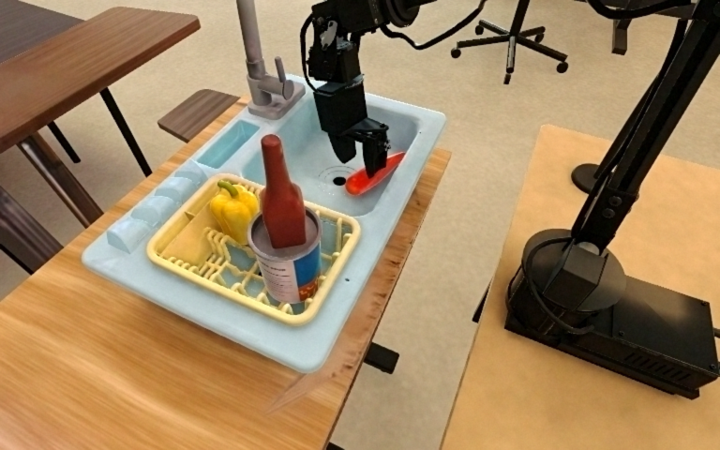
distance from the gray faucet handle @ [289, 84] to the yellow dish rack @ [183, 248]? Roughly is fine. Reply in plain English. That's roughly 10 in.
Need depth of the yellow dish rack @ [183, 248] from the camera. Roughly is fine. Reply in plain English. I'd say 15 in.
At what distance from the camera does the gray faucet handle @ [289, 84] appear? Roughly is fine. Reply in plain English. Estimated at 19 in.
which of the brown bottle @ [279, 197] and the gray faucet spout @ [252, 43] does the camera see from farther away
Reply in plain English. Farther: the gray faucet spout
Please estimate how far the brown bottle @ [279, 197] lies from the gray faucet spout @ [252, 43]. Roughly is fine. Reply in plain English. roughly 10 in
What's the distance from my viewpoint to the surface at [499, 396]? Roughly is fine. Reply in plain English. Looks like 16 in.
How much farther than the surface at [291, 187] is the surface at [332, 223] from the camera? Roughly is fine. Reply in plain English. 4 in more distance.
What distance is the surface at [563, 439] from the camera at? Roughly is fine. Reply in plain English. It's roughly 15 in from the lens.
